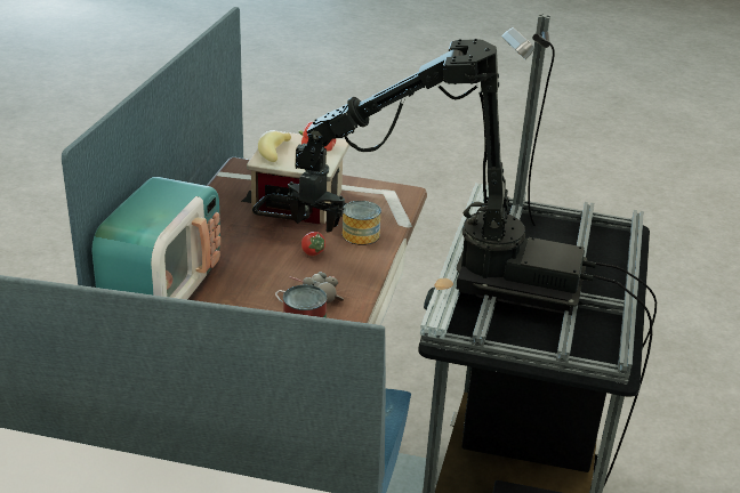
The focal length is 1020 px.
Could a parallel gripper set to 0.2 m close around the tin can at (368, 216)?
a) No
b) Yes

b

